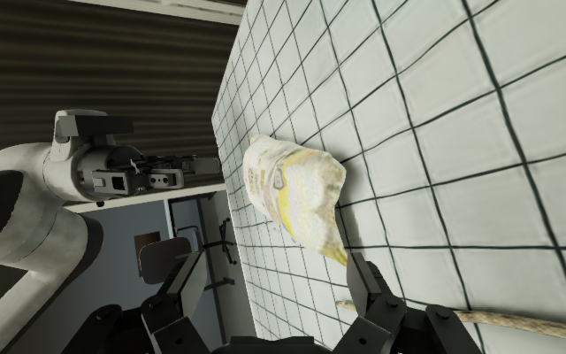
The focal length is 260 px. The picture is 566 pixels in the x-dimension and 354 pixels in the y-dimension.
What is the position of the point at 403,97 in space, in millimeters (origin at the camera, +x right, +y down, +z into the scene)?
(81, -53, 174)

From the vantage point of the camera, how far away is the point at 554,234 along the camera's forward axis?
117 mm

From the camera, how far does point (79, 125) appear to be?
1.053 ft

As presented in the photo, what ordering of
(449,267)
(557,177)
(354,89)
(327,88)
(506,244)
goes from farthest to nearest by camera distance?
(327,88) > (354,89) > (449,267) > (506,244) > (557,177)

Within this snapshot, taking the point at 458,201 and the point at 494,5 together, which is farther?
the point at 458,201

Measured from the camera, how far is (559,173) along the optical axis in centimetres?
11.3

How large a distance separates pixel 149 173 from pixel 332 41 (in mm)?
239

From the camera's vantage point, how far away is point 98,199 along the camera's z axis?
14.77 inches

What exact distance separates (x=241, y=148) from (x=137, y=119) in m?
0.428

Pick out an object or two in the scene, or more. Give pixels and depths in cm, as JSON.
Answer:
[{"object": "rope", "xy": [508, 319], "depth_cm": 13.1}]

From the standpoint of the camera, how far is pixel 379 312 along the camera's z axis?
10.6 centimetres

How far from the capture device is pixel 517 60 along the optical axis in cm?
12.0

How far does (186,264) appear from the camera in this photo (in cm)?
14.0

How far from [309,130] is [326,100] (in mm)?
41

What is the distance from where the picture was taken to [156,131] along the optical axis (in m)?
0.764

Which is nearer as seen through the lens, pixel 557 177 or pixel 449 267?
pixel 557 177

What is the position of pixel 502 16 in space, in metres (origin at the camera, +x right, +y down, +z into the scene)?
(0.103, -0.075, 0.122)

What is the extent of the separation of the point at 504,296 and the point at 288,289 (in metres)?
0.284
